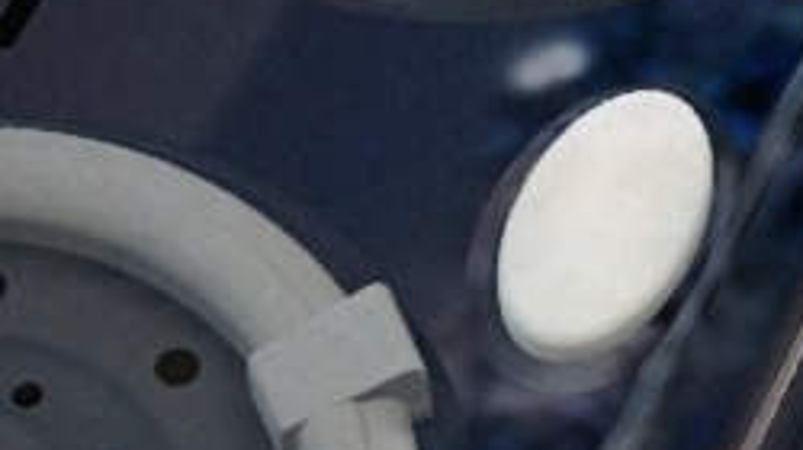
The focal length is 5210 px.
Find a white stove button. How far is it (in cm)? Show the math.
Location: (563, 239)
Endpoints: (524, 186), (687, 268)
Span in pixels = sqrt((687 - 524)^2 + (268 - 186)^2) = 182 px
True span: about 1.7 cm
Depth = focal length * true span / span in pixels = 5210 * 1.7 / 182 = 48.7 cm
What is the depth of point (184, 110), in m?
0.483
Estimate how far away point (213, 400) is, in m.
0.464
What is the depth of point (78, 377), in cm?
46.4
